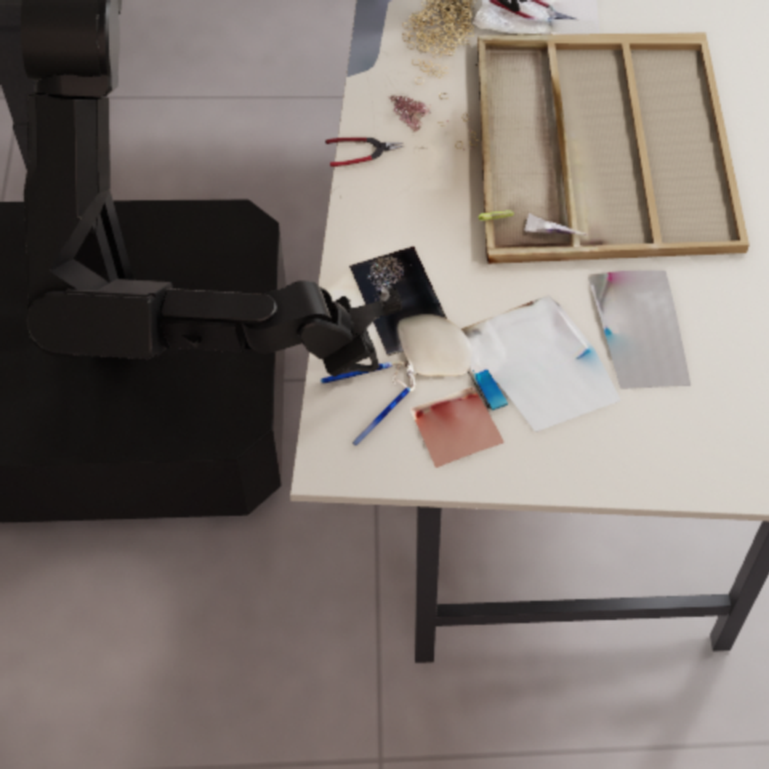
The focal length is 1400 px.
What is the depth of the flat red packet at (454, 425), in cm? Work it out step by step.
Real span ≈ 10.2 cm
Endpoints: (423, 438), (488, 413)
Span in the image = √((488 - 423)² + (438 - 413)²) = 70 px
Distance = focal length × real span / span in the image = 1400 × 10.2 / 70 = 204.0 cm
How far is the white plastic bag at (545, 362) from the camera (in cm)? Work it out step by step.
Real span ≈ 15.9 cm
Endpoints: (495, 382), (591, 345)
Span in the image = √((591 - 495)² + (382 - 345)²) = 103 px
Distance = focal length × real span / span in the image = 1400 × 15.9 / 103 = 216.1 cm
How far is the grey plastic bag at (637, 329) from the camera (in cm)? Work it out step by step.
Real span ≈ 11.6 cm
Endpoints: (605, 337), (677, 321)
Span in the image = √((677 - 605)² + (337 - 321)²) = 74 px
Distance = focal length × real span / span in the image = 1400 × 11.6 / 74 = 219.5 cm
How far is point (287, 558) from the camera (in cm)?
263.6
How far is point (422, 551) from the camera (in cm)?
216.2
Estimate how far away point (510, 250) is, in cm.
215.5
